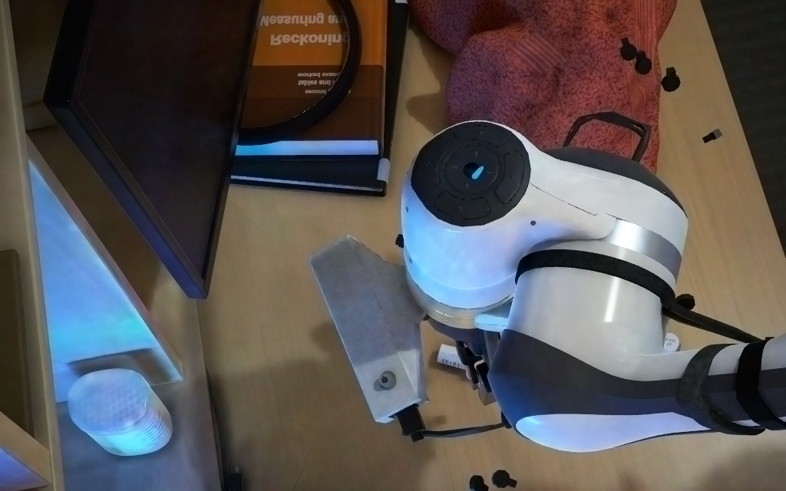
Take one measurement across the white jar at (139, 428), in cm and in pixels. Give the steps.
Actual size ≈ 6.1 cm
Opposite edges: (108, 451), (167, 410)
Size in the image = √((167 - 108)² + (451 - 410)²) = 72 px
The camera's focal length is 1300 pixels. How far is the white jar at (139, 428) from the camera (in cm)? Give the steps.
Depth = focal length · actual size / size in the image = 1300 · 6.1 / 72 = 110.1 cm
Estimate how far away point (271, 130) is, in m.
1.180
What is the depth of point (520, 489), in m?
1.127
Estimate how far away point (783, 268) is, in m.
1.196
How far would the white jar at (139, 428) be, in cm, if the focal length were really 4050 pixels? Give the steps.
Depth = focal length · actual size / size in the image = 4050 · 6.1 / 72 = 343.1 cm
